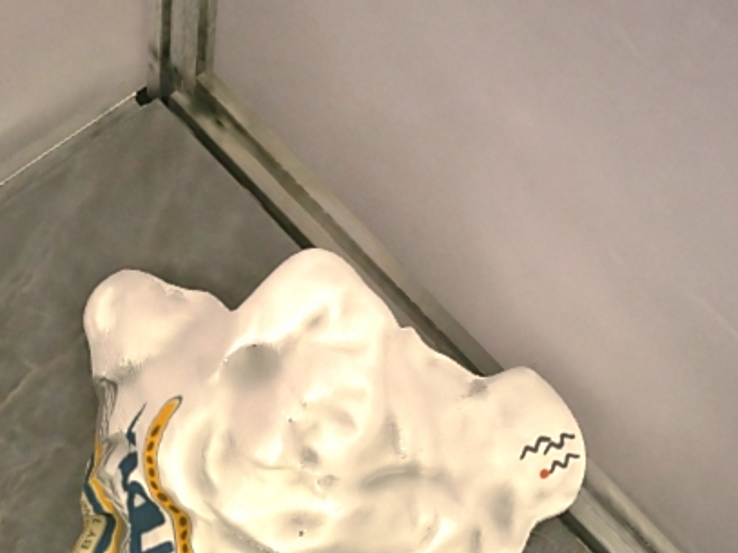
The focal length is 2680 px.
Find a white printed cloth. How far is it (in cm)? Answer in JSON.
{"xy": [211, 530], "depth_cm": 123.9}
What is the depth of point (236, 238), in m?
1.407
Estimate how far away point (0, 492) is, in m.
1.333
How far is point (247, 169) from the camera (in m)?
1.464
